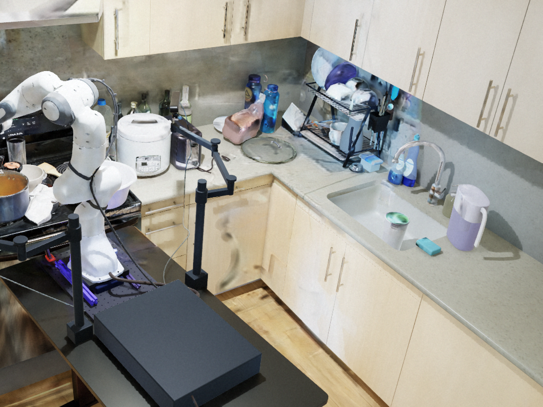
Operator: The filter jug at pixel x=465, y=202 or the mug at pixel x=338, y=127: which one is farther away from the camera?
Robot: The farther one is the mug.
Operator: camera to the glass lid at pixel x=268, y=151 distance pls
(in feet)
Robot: Roughly 11.9 feet from the viewpoint.
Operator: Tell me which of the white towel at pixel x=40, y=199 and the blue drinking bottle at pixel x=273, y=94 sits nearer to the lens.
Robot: The white towel, by the look of it.
